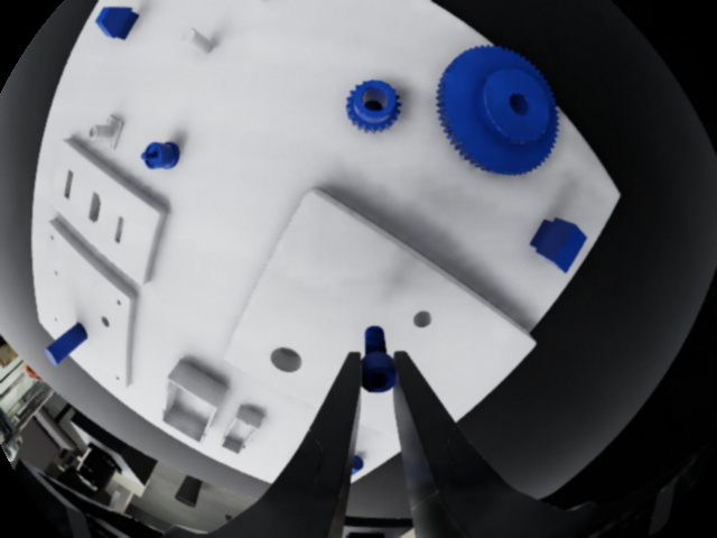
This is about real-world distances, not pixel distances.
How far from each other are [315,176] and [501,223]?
0.093 metres

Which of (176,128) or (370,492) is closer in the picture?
(176,128)

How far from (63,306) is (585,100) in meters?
0.408

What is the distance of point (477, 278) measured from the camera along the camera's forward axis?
0.440 ft

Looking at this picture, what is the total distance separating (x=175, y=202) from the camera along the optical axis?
0.389 feet

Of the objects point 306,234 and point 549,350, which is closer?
point 306,234

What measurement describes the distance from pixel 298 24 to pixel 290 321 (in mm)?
143

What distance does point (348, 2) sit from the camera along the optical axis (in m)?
0.085

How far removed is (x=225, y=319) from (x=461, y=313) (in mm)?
127

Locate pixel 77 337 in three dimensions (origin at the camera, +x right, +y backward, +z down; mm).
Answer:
(-223, -131, 55)

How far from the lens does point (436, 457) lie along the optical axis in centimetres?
5.1

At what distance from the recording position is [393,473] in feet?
0.700

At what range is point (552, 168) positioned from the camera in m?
0.113

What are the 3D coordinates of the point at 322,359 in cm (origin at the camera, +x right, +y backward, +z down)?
(-1.9, -13.5, 4.6)

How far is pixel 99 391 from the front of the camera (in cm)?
19.0

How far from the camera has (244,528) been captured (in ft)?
0.098

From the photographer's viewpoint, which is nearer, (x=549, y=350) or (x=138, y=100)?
(x=138, y=100)
